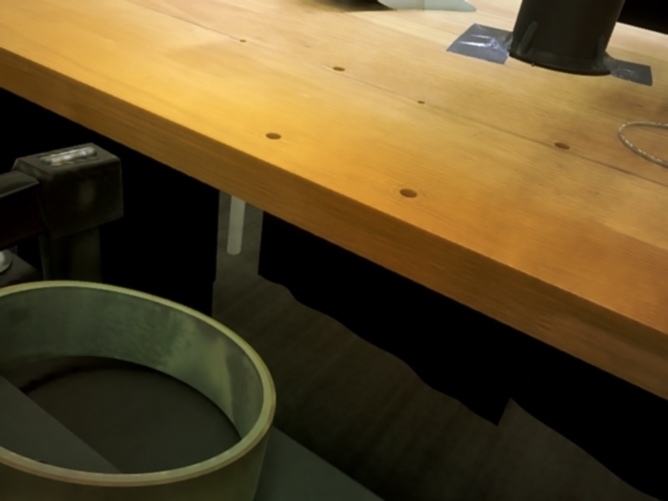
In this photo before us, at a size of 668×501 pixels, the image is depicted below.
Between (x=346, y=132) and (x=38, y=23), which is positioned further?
(x=38, y=23)

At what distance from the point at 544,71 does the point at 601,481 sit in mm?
1031

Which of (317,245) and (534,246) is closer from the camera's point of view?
(534,246)

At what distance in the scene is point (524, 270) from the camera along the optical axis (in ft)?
0.82

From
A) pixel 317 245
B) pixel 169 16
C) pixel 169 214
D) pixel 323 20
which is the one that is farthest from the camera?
pixel 317 245

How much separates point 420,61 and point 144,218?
32.59 inches

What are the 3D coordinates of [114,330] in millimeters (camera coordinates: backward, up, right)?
(-194, -25, -68)

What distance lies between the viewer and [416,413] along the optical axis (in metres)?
1.33

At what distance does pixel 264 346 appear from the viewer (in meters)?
1.44

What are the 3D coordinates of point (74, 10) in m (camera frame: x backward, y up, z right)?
(-0.461, 0.178, -0.192)

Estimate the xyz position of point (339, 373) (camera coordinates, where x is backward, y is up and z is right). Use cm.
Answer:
(-139.7, -27.6, 1.3)

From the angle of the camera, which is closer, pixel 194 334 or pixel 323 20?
pixel 194 334

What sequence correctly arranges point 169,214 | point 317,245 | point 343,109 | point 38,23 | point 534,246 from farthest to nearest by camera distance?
point 317,245 → point 169,214 → point 38,23 → point 343,109 → point 534,246

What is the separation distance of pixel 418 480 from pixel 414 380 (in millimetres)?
266

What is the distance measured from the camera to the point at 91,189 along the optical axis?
21.9 centimetres

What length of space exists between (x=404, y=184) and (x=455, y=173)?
0.04m

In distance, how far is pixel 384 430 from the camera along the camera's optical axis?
1.28 m

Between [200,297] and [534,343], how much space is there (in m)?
0.70

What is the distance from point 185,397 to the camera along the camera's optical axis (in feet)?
0.64

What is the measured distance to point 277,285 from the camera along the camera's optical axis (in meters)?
1.63

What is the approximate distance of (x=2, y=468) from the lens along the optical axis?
116 millimetres

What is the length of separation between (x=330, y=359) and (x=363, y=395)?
12.4 cm

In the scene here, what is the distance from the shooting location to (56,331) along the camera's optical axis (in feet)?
0.61
